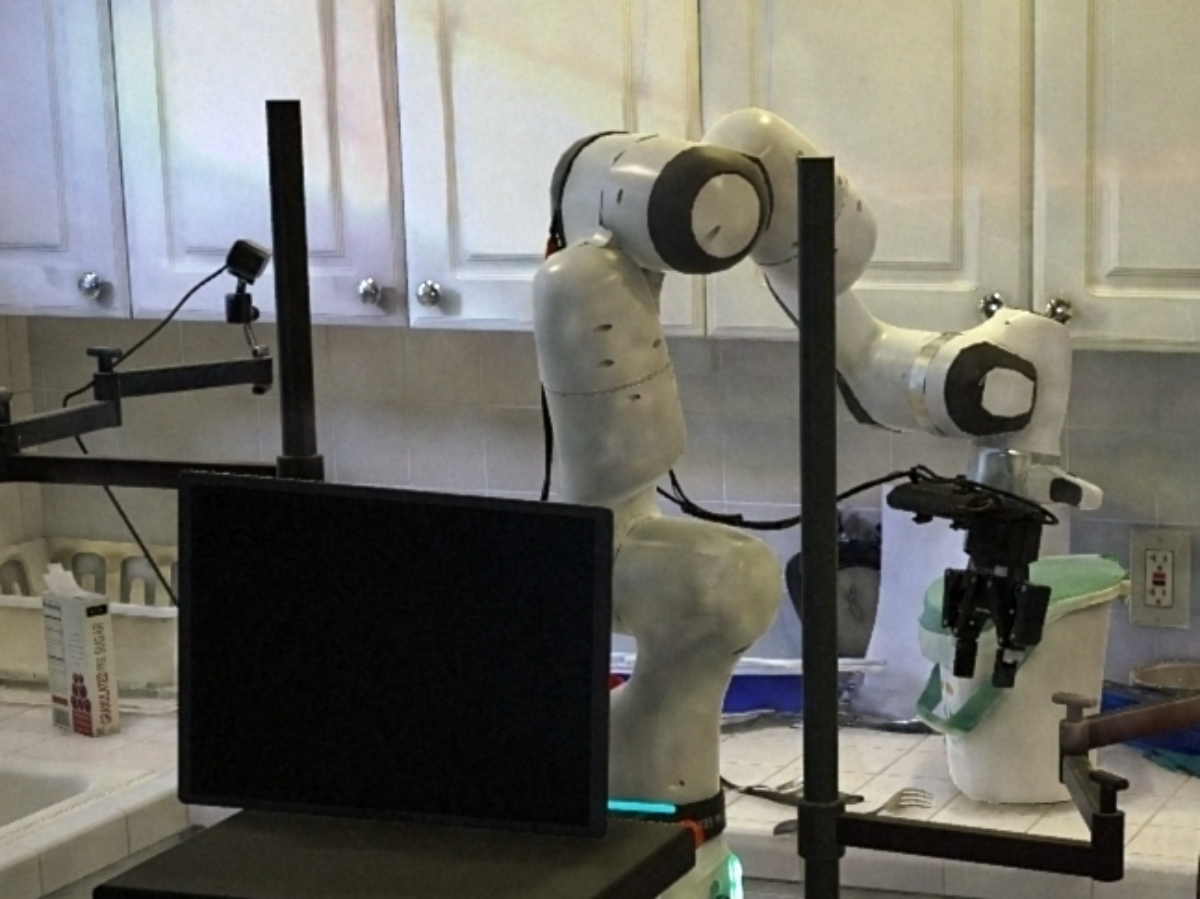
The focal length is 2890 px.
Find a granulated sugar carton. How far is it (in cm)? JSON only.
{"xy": [71, 607], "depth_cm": 343.2}
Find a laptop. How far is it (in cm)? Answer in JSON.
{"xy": [470, 696], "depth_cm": 224.6}
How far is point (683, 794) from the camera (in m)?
2.524
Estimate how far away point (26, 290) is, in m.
3.559
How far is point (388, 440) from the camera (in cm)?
378.7
